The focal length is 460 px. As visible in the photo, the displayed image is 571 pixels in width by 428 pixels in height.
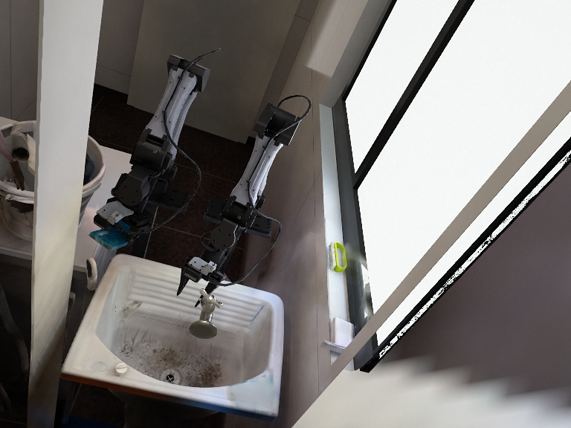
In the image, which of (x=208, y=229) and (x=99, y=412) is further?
(x=208, y=229)

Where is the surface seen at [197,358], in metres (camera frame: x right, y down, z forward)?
(-0.274, 0.450, 1.447)

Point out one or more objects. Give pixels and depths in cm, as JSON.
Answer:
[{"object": "wall tap", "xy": [197, 328], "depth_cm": 91.1}]

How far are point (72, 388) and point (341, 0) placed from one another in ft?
6.570

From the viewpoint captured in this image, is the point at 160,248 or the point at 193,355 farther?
the point at 160,248

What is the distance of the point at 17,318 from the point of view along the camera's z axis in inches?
58.01

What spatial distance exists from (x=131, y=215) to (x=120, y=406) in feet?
3.742

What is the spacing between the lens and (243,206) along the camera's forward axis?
1166mm

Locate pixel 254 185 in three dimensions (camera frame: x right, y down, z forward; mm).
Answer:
(-75, -70, 1131)

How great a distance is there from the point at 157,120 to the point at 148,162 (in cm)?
10.2

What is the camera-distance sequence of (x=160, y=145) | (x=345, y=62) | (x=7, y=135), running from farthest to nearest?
(x=345, y=62)
(x=7, y=135)
(x=160, y=145)

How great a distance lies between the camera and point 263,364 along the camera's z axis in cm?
127.0

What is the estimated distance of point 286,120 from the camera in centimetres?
113.4

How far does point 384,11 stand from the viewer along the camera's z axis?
174.2 centimetres

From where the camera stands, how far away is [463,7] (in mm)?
1119

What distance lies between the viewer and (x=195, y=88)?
1.193 metres

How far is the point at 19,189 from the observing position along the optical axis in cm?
112.3

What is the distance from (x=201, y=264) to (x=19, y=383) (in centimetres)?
99.7
